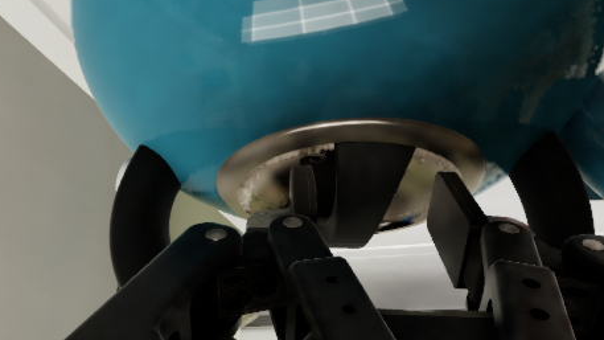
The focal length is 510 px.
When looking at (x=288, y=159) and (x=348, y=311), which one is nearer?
(x=348, y=311)

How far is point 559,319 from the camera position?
0.089 meters

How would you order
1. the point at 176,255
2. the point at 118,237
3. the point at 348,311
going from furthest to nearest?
the point at 118,237 → the point at 176,255 → the point at 348,311

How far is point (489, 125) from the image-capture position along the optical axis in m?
0.154

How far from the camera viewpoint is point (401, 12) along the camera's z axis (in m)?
0.126

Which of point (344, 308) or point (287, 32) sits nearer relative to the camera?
point (344, 308)

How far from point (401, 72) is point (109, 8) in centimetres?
8.3

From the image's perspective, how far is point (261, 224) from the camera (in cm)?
13.5

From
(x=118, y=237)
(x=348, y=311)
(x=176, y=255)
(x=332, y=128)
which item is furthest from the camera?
(x=118, y=237)

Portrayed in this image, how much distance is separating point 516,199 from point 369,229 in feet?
1.292

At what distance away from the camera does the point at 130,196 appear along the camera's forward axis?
0.171 meters

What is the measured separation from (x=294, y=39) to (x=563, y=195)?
10.4 cm

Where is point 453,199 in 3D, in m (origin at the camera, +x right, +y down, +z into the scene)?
(0.044, 0.009, 0.148)

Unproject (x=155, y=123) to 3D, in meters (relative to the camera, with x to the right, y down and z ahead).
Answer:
(-0.047, -0.014, 0.163)

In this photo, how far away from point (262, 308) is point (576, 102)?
127mm

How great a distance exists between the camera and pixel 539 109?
15.9 cm

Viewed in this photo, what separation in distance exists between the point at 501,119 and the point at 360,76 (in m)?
0.049

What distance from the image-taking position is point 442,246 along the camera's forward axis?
0.517 feet

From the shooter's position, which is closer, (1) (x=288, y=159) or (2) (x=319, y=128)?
(2) (x=319, y=128)

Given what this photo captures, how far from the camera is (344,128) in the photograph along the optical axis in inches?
5.68

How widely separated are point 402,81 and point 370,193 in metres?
0.037

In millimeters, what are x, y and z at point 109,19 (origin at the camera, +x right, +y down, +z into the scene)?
(-55, -43, 148)

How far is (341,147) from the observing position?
14.9cm
